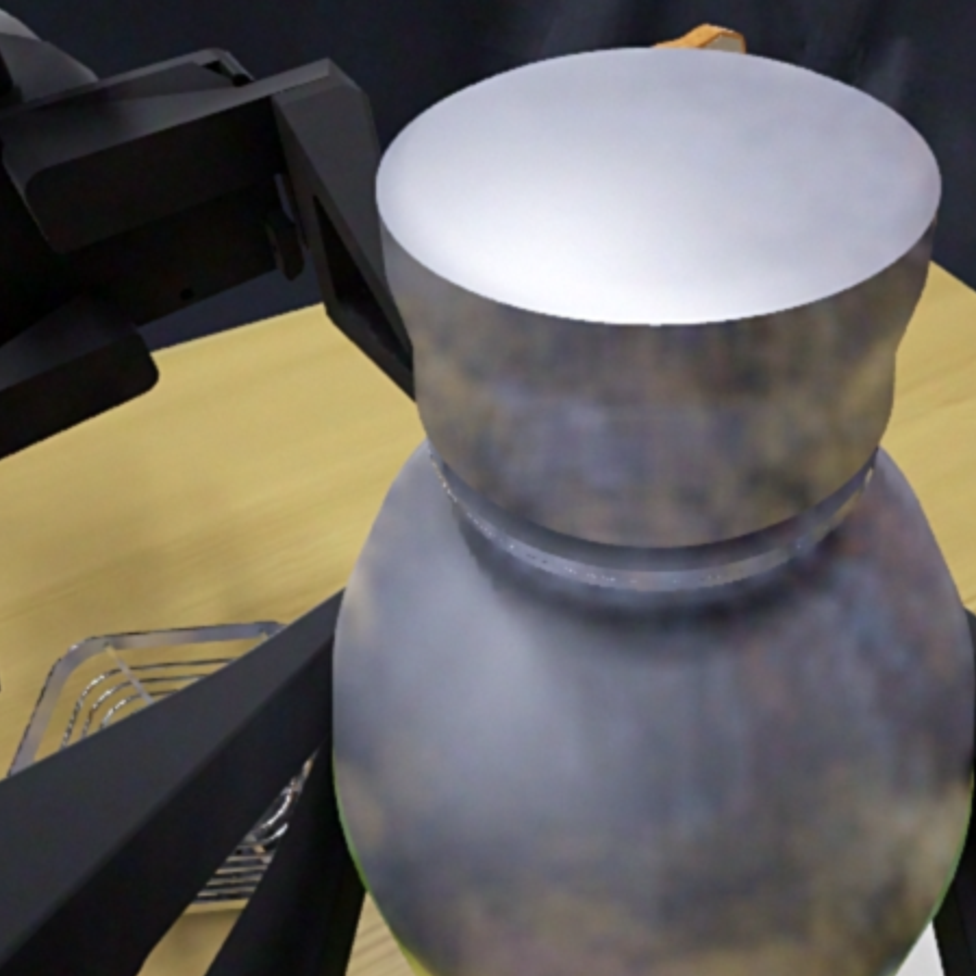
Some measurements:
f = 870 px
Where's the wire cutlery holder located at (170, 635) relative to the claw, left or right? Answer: left
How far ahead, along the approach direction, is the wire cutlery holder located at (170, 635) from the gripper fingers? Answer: 162mm
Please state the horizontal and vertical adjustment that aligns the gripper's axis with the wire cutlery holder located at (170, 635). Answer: left 185mm / down 172mm
